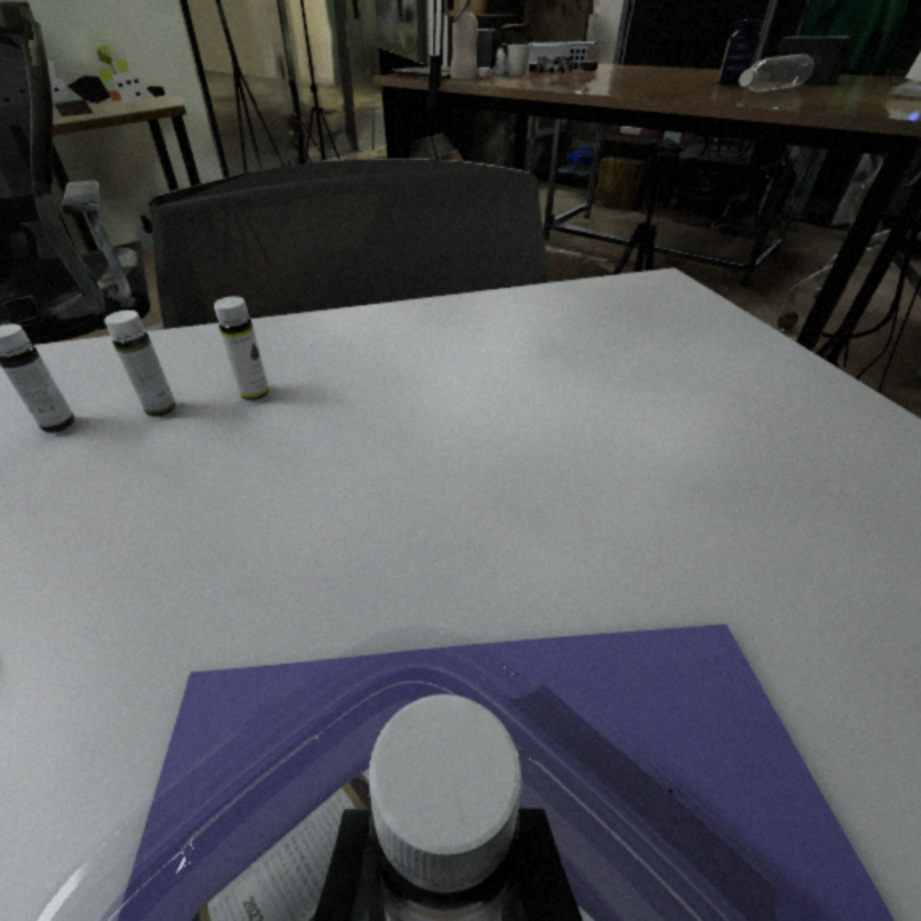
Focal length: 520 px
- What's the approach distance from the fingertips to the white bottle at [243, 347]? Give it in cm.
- about 29.0 centimeters
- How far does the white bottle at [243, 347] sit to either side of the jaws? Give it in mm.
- 141 millimeters left
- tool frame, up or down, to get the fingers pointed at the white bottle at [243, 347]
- up
